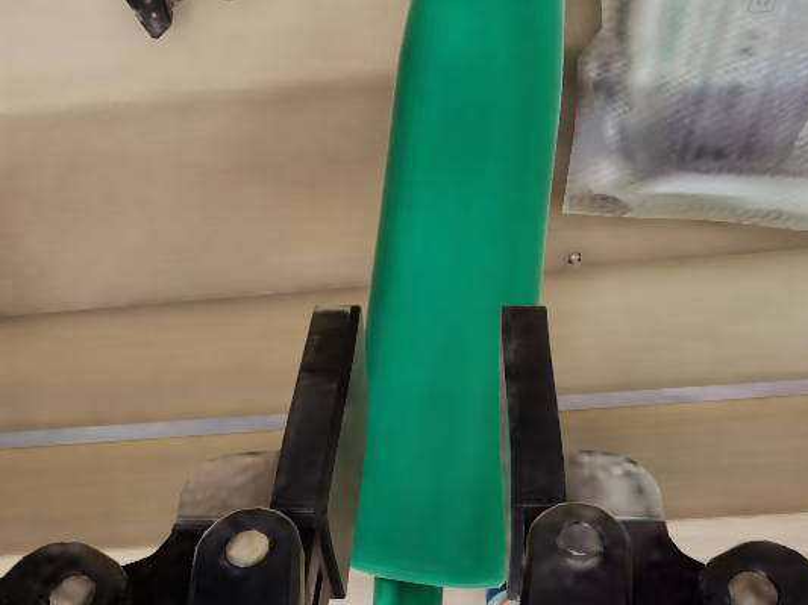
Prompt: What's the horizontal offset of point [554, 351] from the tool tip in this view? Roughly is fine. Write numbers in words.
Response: Right by four centimetres

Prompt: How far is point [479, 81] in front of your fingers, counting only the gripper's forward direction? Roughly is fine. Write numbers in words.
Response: Thirteen centimetres

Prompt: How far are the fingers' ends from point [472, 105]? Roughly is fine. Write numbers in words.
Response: Thirteen centimetres

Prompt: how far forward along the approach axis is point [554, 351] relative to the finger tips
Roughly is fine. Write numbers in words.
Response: Seventeen centimetres

